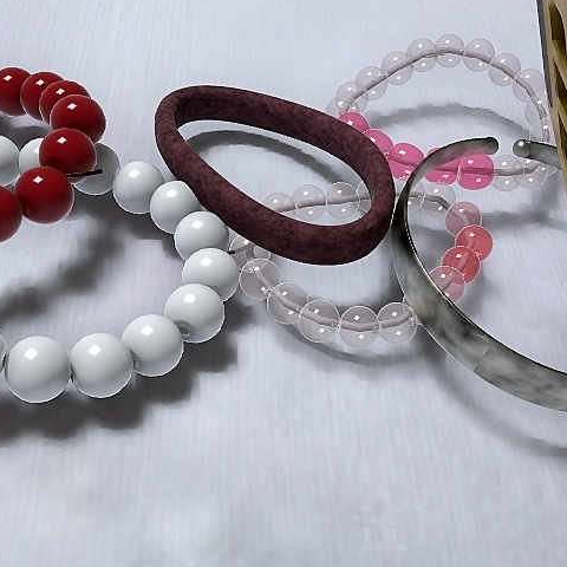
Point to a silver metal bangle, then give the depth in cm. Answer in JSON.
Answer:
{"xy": [444, 326], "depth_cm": 14.7}

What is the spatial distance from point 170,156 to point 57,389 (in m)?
0.053

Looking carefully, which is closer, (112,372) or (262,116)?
(112,372)

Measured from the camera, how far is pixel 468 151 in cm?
17.9

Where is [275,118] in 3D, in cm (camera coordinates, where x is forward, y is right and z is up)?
(19.0, -0.2, 3.6)

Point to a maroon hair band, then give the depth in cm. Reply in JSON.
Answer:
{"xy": [353, 247], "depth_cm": 15.6}

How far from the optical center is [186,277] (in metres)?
0.154

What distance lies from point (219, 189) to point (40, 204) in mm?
31

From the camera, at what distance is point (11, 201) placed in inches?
5.80

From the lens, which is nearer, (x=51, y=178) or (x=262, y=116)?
(x=51, y=178)

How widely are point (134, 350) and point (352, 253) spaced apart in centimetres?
4.3

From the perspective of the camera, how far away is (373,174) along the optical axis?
167 millimetres

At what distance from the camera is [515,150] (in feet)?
0.598

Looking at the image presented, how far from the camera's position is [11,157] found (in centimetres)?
16.9

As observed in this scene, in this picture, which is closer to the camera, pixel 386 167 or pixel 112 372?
pixel 112 372

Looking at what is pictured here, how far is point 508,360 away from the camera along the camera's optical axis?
14.2cm

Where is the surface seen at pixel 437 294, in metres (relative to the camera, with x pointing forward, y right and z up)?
(0.146, 0.026, -0.002)

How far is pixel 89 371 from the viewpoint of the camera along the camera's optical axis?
0.136 meters

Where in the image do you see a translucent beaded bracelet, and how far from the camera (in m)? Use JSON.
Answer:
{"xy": [259, 287], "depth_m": 0.156}
